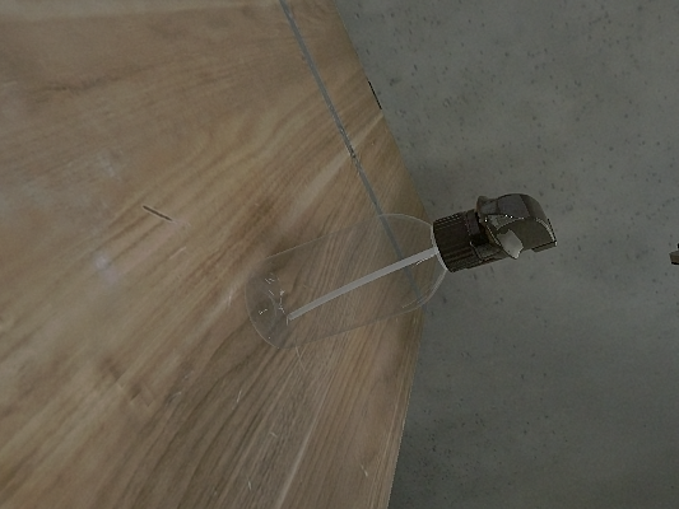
Estimate the distance from the camera to the clear spray bottle at [298, 307]. (Unit: cm) Use a full sentence. Measured from the camera, the clear spray bottle at [298, 307] is 35.7 cm away.
So which is further, pixel [654, 308] or pixel [124, 33]? Use a full sentence. Of pixel [654, 308] and pixel [124, 33], the more distant from the viewpoint is pixel [654, 308].
Estimate depth: the black spray cap at [510, 219]. (Unit: cm) Use a full sentence. The scene depth at the black spray cap at [510, 219] is 31.2 cm.
the depth at pixel [561, 400]? (Unit: cm) Tell me briefly. From the lens, pixel [561, 400] is about 101.6 cm away.
Which is further into the scene, pixel [344, 97] or pixel [610, 244]? Use a full sentence. Looking at pixel [344, 97] and pixel [610, 244], the one further back is pixel [610, 244].
